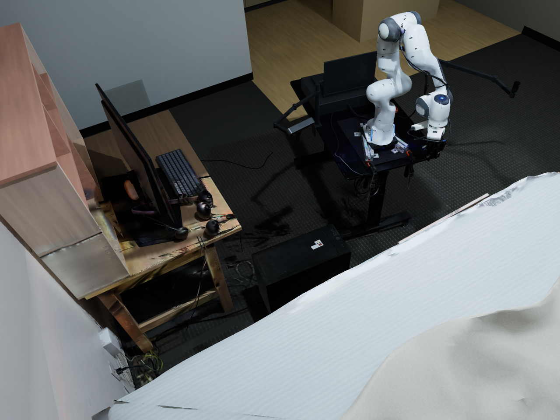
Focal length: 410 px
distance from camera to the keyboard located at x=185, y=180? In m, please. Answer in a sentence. I'd estimate 2.34 m.
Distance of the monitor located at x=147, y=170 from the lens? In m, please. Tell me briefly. Depth: 1.78 m.
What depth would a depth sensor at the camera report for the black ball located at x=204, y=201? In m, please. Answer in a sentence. It's about 2.16 m away.
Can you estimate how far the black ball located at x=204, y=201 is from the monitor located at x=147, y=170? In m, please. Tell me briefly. Around 0.44 m, point to point.
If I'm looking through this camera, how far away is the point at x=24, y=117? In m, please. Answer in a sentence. I'd say 1.56 m.
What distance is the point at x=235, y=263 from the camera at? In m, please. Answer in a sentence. Its depth is about 2.90 m.
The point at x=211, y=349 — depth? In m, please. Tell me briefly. About 1.29 m from the camera.
